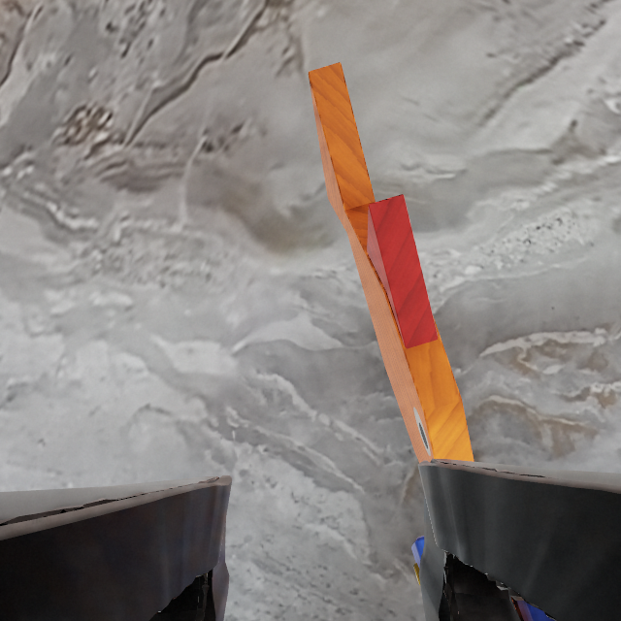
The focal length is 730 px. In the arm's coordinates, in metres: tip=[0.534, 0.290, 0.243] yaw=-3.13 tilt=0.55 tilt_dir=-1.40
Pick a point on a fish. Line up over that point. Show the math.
Fish: pixel (444, 439)
Spot straight below the gripper: (361, 553)
Error right in the image ≈ 0.021 m
Error up in the image ≈ 0.020 m
Image right, in the arm's axes = (cos(yaw), sin(yaw)) = (cos(-3.13), sin(-3.13)) = (-1.000, -0.012)
Image up, in the arm's axes = (-sin(yaw), cos(yaw)) = (0.012, -1.000)
Move = error right × image right + error up × image up = 0.021 × (-1.000, -0.012) + 0.020 × (0.012, -1.000) = (-0.021, -0.020) m
Goal = tip + move = (0.534, 0.290) + (-0.021, -0.020) = (0.513, 0.270) m
Distance to move = √((-0.021)² + (-0.020)²) = 0.029 m
Already lined up (within 0.02 m)? 0.029 ≥ 0.02, so no
